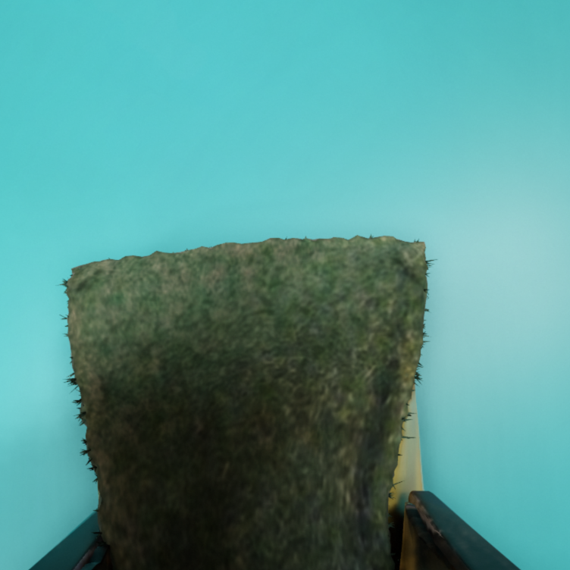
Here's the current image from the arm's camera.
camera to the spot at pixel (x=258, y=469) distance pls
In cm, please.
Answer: around 8 cm
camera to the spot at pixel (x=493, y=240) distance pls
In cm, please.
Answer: around 12 cm
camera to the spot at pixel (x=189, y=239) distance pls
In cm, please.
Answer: around 12 cm
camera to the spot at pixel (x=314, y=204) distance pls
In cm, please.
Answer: around 12 cm
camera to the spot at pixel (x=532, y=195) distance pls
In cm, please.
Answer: around 13 cm
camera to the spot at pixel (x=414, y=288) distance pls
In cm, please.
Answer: around 9 cm
